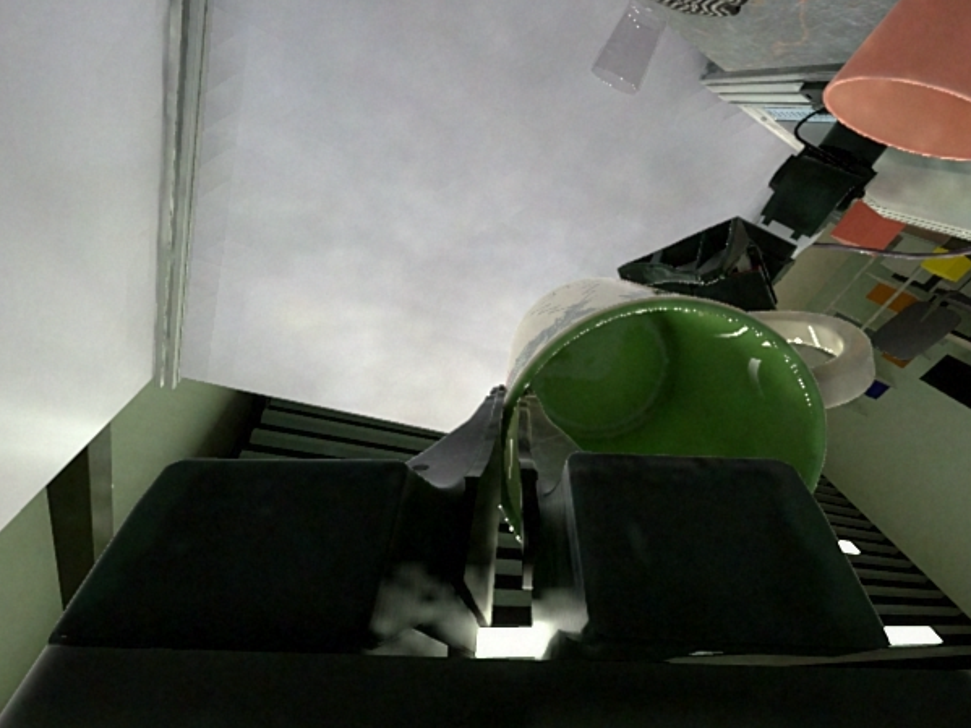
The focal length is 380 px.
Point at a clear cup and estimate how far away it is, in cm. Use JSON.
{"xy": [641, 15], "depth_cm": 50.7}
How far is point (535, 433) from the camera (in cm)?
9.6
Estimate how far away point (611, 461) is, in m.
0.03
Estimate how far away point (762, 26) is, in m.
0.44
